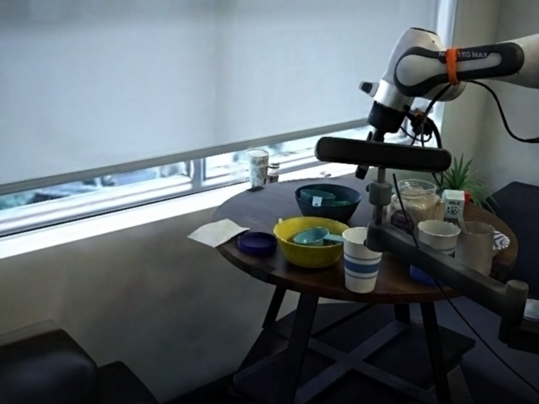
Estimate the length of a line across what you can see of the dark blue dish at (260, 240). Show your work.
Actual size ~ 9.0 cm
Edge pixels: (238, 243), (277, 243)
Size in the image = 277 - 238 = 39 px
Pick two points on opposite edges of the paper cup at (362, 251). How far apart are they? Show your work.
Actual size ~ 13.6 cm
Edge pixels: (361, 227), (365, 293)
Size in the image = sqrt((365 - 361)**2 + (293 - 227)**2) = 66 px
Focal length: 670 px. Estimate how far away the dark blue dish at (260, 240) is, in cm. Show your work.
Depth = focal length * actual size / size in the image = 670 * 9.0 / 39 = 154.6 cm
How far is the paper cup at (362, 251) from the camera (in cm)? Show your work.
Depth = focal length * actual size / size in the image = 670 * 13.6 / 66 = 138.1 cm
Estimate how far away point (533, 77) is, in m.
1.234
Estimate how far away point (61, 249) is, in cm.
203.0
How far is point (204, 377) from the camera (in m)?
2.579
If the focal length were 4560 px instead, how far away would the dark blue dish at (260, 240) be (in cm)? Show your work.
Depth = focal length * actual size / size in the image = 4560 * 9.0 / 39 = 1052.3 cm
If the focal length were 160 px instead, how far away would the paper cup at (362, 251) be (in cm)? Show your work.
Depth = focal length * actual size / size in the image = 160 * 13.6 / 66 = 33.0 cm
